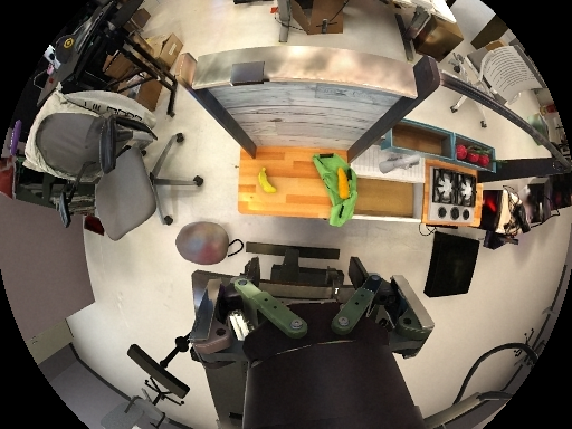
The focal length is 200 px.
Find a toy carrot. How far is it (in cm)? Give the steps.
Location: (342, 175)
Edge pixels: (342, 168), (344, 198)
Size in the image = √((344 − 342)² + (198 − 168)²) = 30 px
Physical size ≈ 10.1 cm
Distance from the camera = focal length × physical size / size in the image = 200 × 10.1 / 30 = 67.3 cm
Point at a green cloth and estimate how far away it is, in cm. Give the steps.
Location: (331, 161)
Edge pixels: (330, 153), (348, 219)
Size in the image = √((348 − 330)² + (219 − 153)²) = 68 px
Physical size ≈ 24.0 cm
Distance from the camera = focal length × physical size / size in the image = 200 × 24.0 / 68 = 70.6 cm
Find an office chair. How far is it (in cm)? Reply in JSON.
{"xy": [73, 153], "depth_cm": 61.9}
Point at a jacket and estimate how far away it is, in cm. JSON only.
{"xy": [126, 105], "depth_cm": 70.6}
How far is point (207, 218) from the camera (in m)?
1.326
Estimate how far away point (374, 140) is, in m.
0.409
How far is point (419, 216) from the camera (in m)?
0.693
